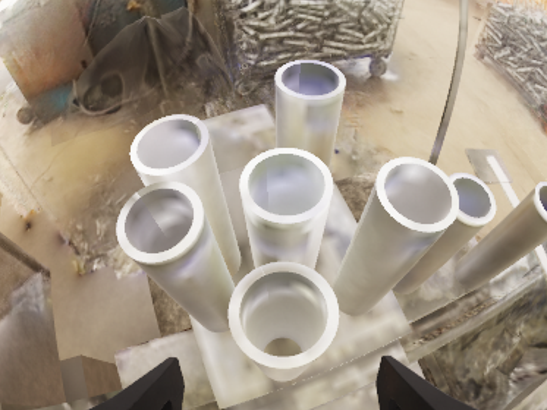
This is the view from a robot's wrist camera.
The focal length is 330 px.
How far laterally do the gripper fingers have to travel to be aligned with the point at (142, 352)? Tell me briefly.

From here, 151 mm to the left.

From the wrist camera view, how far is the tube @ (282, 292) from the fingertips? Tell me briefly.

About 61 mm.

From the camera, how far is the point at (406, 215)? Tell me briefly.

Roughly 203 mm.

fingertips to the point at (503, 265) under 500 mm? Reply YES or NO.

YES

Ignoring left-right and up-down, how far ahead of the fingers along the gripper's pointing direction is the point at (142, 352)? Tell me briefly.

About 176 mm, forward only.

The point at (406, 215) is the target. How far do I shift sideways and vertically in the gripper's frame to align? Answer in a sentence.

Move 82 mm to the right and 17 mm up.

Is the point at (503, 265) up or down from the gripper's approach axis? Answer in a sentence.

Move down.

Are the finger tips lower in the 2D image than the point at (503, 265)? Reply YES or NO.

YES.

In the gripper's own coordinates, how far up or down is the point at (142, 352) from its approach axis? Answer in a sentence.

The up/down move of the end effector in its own frame that lines it up with the point at (142, 352) is 155 mm down.

